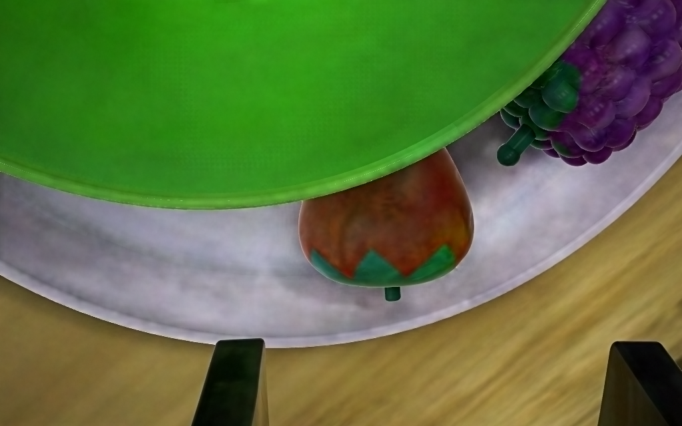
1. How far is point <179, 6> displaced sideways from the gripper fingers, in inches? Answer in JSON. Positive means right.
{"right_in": -2.0}
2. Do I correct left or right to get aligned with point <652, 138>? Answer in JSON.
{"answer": "right"}
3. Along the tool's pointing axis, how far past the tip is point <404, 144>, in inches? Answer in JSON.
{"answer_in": 1.0}
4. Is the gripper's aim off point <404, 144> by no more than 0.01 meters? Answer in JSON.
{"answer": false}
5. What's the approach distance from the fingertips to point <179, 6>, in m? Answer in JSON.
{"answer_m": 0.072}
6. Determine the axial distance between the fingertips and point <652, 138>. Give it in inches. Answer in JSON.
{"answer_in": 3.7}
